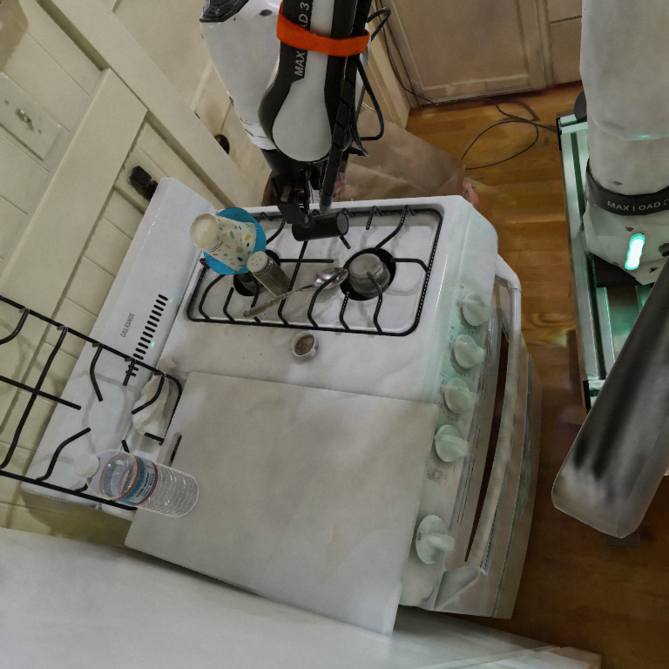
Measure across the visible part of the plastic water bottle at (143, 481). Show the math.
Physical span ≈ 6.2 cm
Edge pixels: (135, 506), (151, 460)
Apparent span = √((151 − 135)² + (506 − 460)²) = 49 px
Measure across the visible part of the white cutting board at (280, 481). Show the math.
Physical span ≈ 28.9 cm
Edge pixels: (257, 593), (301, 385)
Apparent span = √((301 − 257)² + (593 − 385)²) = 213 px
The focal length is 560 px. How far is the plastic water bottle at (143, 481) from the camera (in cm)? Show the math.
Distance from the camera = focal length × physical span / apparent span = 560 × 6.2 / 49 = 70.9 cm
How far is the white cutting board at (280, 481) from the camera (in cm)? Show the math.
Distance from the camera = focal length × physical span / apparent span = 560 × 28.9 / 213 = 76.0 cm
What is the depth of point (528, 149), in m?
2.02
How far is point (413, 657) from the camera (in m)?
0.53
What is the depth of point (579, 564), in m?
1.41
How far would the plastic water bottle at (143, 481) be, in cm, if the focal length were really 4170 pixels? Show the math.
Distance from the camera = focal length × physical span / apparent span = 4170 × 6.2 / 49 = 527.6 cm
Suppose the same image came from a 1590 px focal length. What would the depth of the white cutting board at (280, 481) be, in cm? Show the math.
Distance from the camera = focal length × physical span / apparent span = 1590 × 28.9 / 213 = 215.7 cm
